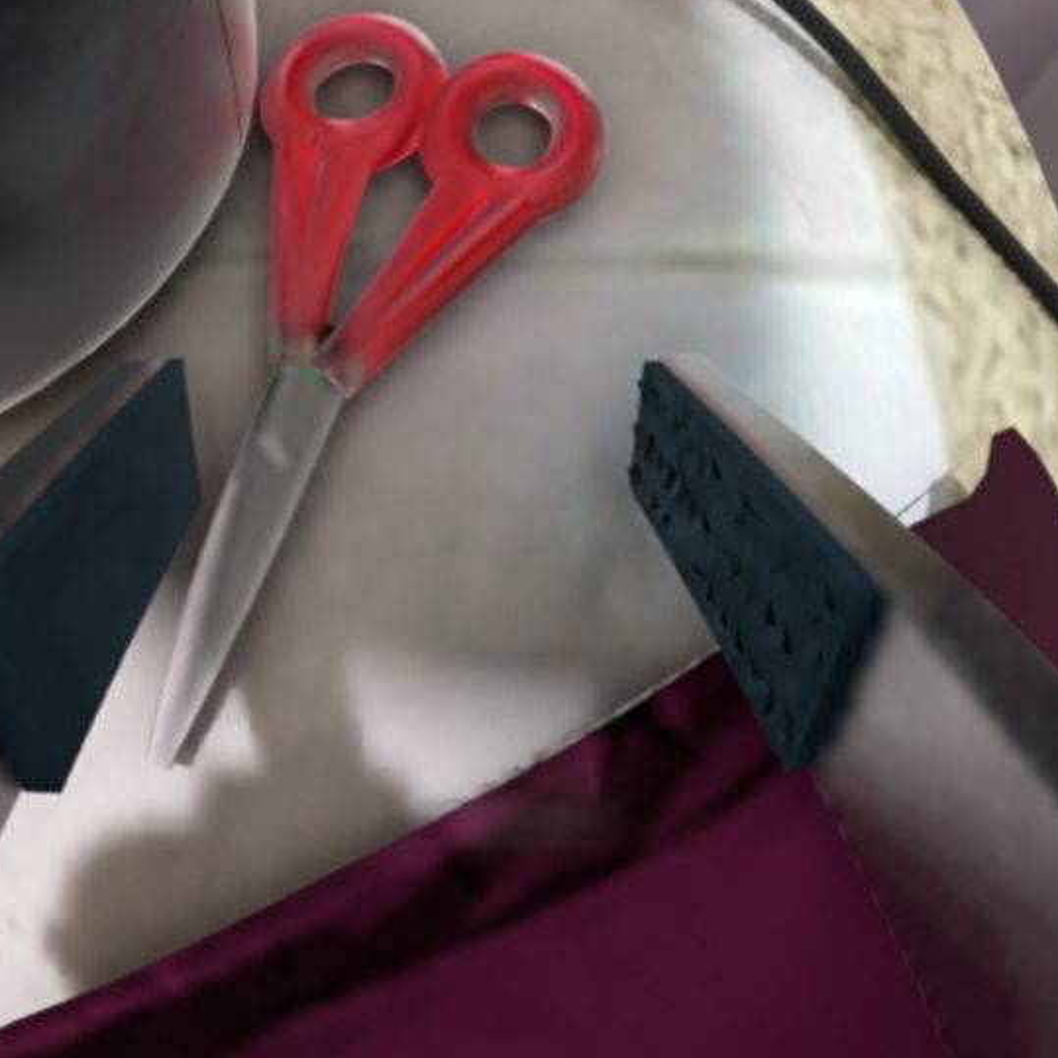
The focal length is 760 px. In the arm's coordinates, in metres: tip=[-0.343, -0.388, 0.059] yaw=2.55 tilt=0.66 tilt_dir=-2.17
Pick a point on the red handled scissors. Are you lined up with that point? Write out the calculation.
Red handled scissors: pixel (269, 468)
Where the gripper would land if it went straight down: (411, 465)
Gap right in the image ≈ -0.021 m
Gap up in the image ≈ -0.002 m
Image right, in the arm's axes = (cos(yaw), sin(yaw)) = (cos(2.55), sin(2.55)) = (-0.830, 0.558)
Image up, in the arm's axes = (-sin(yaw), cos(yaw)) = (-0.558, -0.830)
Move = gap right · image right + gap up · image up = -0.021 · (-0.830, 0.558) + (-0.002) · (-0.558, -0.830) = (0.019, -0.010) m
Goal = tip + move = (-0.343, -0.388) + (0.019, -0.010) = (-0.324, -0.398) m
Distance to move = √(0.019² + (-0.010)²) = 0.021 m
Lined up (within 0.02 m)? 0.021 ≥ 0.02, so no
